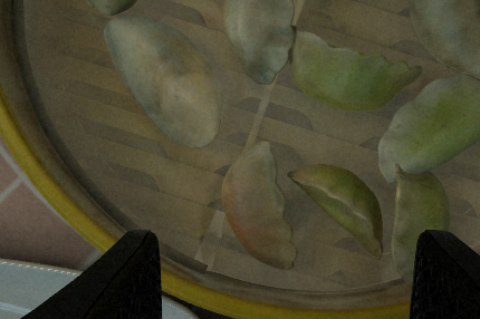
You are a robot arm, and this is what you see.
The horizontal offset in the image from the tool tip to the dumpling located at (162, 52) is 1.6 inches to the left.
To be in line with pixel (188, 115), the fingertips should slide 1.2 inches to the left.
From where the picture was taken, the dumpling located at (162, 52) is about 8.7 inches away.
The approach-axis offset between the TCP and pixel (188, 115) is 4.1 inches.
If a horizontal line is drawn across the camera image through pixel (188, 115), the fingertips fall below it.
